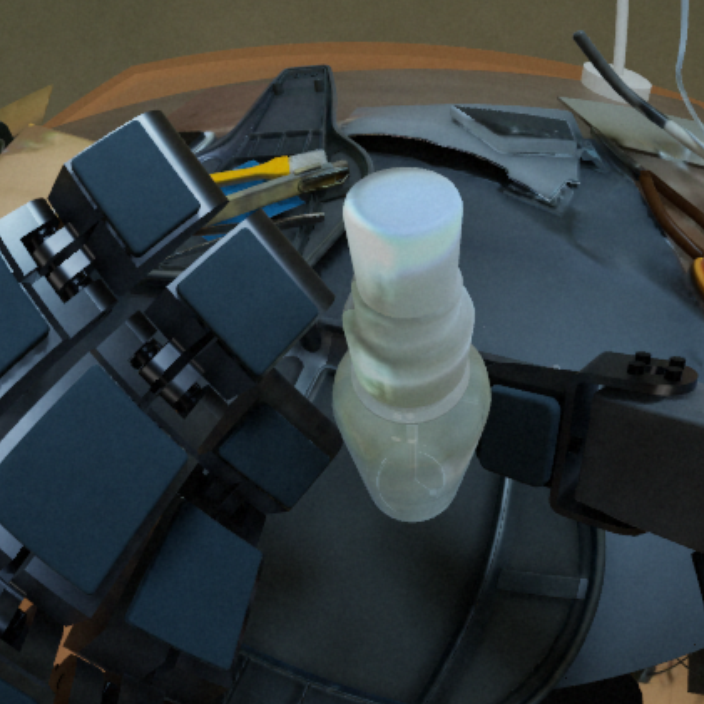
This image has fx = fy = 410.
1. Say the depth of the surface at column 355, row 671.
The depth is 126 millimetres.
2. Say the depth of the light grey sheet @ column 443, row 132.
The depth is 292 millimetres.
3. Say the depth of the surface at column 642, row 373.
The depth is 66 millimetres.
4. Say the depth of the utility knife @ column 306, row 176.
The depth is 260 millimetres.
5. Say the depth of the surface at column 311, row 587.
The depth is 147 millimetres.
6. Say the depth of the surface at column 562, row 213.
The depth is 249 millimetres.
